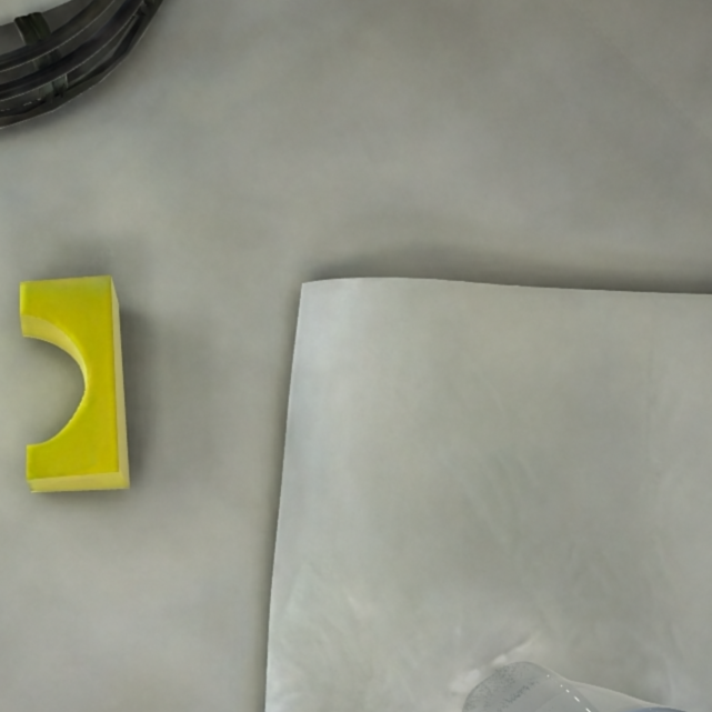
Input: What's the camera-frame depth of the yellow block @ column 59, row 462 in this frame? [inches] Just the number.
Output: 23.3
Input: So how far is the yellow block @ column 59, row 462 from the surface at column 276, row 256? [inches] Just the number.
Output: 4.1
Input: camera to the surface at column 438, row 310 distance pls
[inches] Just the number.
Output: 24.5
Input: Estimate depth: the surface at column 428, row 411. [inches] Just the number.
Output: 24.4
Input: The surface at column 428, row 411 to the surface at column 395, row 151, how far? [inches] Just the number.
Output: 3.7
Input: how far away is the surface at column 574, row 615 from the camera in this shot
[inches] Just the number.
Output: 24.6
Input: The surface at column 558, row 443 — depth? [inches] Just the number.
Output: 24.8
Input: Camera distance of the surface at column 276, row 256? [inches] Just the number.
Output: 25.4
